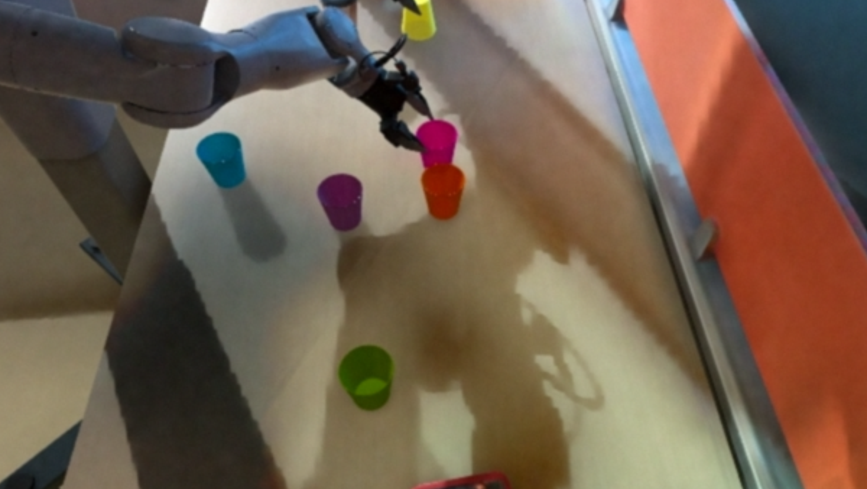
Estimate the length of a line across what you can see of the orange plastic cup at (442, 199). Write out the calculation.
Physical span: about 9.9 cm
Opposite edges: (442, 163), (442, 219)
Apparent span = 219 - 163 = 56 px
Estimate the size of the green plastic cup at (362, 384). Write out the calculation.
Physical span: about 9.2 cm
Opposite edges: (359, 407), (370, 344)
Apparent span = sqrt((370 - 359)^2 + (407 - 344)^2) = 64 px
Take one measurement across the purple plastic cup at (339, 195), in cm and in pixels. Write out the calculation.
Physical span: about 9.8 cm
Opposite edges: (339, 173), (339, 230)
Apparent span = 230 - 173 = 57 px
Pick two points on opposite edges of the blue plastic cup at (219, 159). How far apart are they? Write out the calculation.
Physical span: about 10.0 cm
Opposite edges: (216, 133), (224, 188)
Apparent span = sqrt((224 - 216)^2 + (188 - 133)^2) = 56 px
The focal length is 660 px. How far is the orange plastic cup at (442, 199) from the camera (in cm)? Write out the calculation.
Distance = focal length * physical span / apparent span = 660 * 9.9 / 56 = 116.7 cm
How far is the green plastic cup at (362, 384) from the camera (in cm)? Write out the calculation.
Distance = focal length * physical span / apparent span = 660 * 9.2 / 64 = 94.9 cm
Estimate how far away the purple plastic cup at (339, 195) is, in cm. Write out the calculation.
Distance = focal length * physical span / apparent span = 660 * 9.8 / 57 = 113.5 cm
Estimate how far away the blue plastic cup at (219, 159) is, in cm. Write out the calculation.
Distance = focal length * physical span / apparent span = 660 * 10.0 / 56 = 117.9 cm
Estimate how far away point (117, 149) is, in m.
1.159
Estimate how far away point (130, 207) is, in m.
1.200
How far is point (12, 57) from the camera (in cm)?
70.3
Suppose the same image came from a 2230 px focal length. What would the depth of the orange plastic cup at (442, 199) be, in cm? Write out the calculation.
Distance = focal length * physical span / apparent span = 2230 * 9.9 / 56 = 394.2 cm
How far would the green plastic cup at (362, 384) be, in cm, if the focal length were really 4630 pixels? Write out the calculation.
Distance = focal length * physical span / apparent span = 4630 * 9.2 / 64 = 665.6 cm
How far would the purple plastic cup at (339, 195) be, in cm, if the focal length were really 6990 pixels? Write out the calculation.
Distance = focal length * physical span / apparent span = 6990 * 9.8 / 57 = 1201.8 cm
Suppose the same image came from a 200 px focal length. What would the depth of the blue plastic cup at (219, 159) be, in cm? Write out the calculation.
Distance = focal length * physical span / apparent span = 200 * 10.0 / 56 = 35.7 cm
